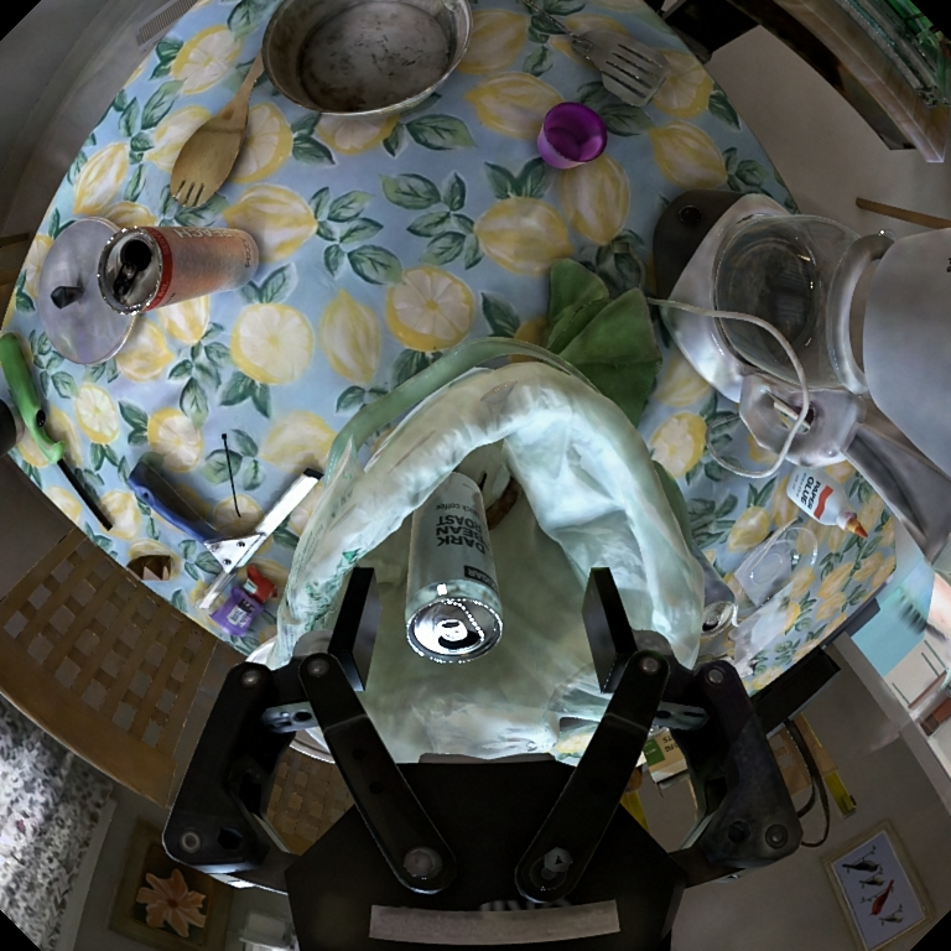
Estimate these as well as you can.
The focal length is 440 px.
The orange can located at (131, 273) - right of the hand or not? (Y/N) N
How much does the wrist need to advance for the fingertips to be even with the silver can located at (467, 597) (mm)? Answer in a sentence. The forward offset of the silver can located at (467, 597) from the gripper's fingertips along the gripper's axis is 47 mm.
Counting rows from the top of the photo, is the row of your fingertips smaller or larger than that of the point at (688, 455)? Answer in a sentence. The row number is larger for the fingertips.
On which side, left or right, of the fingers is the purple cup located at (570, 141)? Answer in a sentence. With the gripper as reference, the purple cup located at (570, 141) sits to the right.
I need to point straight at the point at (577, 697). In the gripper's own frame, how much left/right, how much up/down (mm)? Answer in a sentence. The sideways and vertical offset from the gripper's axis to the point at (577, 697) is 63 mm right and 143 mm down.
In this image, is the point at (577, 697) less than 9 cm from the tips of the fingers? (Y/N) N
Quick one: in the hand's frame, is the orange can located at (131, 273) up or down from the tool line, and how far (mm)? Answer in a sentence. The gripper's vertical error to the orange can located at (131, 273), expressed in its own frame, is 117 mm up.
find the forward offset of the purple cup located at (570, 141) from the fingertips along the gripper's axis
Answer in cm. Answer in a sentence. The forward distance from the fingertips along the gripper's pointing direction to the purple cup located at (570, 141) is 28 cm.
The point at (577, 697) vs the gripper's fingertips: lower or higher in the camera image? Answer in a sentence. The point at (577, 697) is lower in the camera image.
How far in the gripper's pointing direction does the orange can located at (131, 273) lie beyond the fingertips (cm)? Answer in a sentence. Depth-wise, along the approach, the orange can located at (131, 273) lies in front of the fingers by 11 cm.
